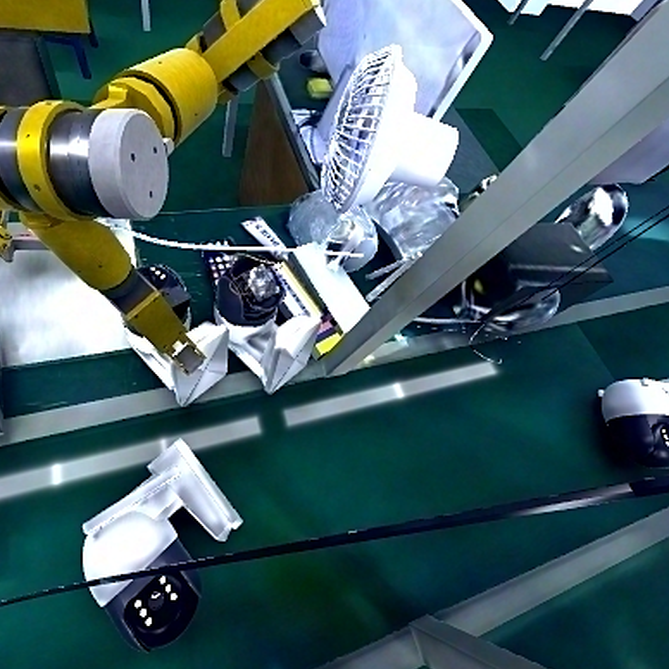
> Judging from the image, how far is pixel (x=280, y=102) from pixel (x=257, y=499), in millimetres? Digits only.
1074
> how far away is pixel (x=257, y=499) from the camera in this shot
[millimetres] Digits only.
615
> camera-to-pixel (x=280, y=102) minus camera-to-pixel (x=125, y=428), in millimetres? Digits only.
496
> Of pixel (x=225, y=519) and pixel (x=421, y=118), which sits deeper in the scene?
pixel (x=225, y=519)
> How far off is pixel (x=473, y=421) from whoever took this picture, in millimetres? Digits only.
835
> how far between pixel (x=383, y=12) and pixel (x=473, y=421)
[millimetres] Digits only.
904
